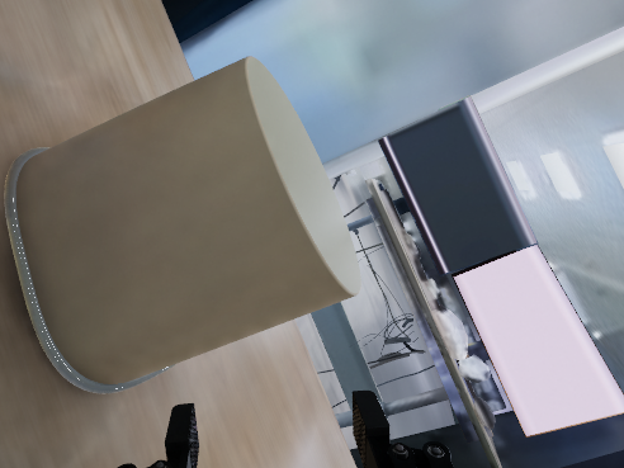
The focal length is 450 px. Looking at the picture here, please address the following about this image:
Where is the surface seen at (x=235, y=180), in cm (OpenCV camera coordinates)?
(-3.1, -2.1, 17.4)

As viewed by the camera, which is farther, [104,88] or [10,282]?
[104,88]

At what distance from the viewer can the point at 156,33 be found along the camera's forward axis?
1.548 ft

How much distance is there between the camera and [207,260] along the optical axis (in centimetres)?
17.9

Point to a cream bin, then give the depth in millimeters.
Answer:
[214, 192], 175 millimeters

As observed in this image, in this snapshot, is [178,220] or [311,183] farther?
[311,183]

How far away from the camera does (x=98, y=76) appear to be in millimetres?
319

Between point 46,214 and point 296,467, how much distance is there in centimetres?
31.1

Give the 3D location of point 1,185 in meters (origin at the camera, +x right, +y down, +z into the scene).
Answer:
(-0.152, -0.023, 0.198)

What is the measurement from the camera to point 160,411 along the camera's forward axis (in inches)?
10.01

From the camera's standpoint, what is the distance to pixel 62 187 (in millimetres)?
191

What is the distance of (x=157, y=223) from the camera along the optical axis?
0.590 ft

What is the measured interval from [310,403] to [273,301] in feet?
1.088

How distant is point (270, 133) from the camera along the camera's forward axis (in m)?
0.183

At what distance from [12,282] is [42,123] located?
0.346 ft

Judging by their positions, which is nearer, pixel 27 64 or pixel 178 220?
pixel 178 220

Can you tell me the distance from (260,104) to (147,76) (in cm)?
27.6

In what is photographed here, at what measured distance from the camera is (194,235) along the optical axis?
17.8cm
